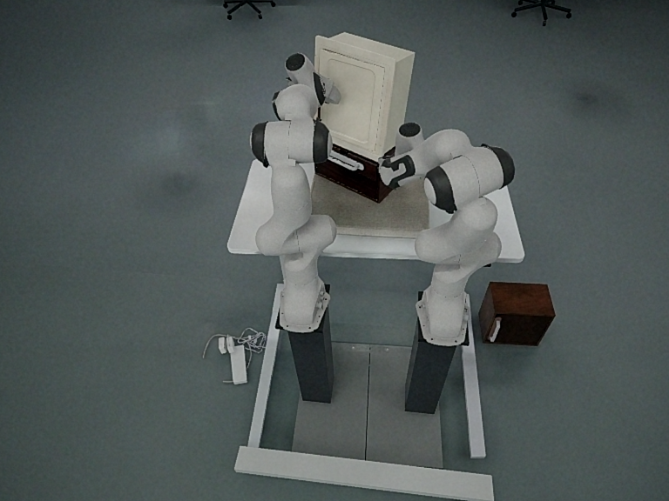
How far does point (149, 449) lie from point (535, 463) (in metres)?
1.803

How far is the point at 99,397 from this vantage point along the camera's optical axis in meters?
2.376

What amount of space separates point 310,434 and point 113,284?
5.205 ft

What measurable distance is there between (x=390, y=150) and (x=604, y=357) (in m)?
1.645

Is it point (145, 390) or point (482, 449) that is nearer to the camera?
point (482, 449)

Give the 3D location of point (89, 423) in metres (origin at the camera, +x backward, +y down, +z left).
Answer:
(-2.287, 0.862, 1.223)

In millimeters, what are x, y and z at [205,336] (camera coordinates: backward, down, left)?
(-2593, 485, 731)

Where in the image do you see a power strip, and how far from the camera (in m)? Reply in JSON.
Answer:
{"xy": [237, 370], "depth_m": 2.413}

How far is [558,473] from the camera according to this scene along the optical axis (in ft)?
6.752

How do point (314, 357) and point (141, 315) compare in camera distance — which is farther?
point (141, 315)

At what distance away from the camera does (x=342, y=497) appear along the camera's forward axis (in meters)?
2.027

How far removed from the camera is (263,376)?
2339 millimetres

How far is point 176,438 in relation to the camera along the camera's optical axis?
2.221 m

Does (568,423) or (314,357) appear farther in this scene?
(568,423)

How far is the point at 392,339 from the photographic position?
253.5 centimetres

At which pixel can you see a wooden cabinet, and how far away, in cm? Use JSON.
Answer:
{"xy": [516, 310], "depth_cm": 227.6}

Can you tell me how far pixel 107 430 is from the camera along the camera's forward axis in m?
2.258

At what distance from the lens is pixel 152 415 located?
2.302m

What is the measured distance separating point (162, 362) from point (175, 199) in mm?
1331
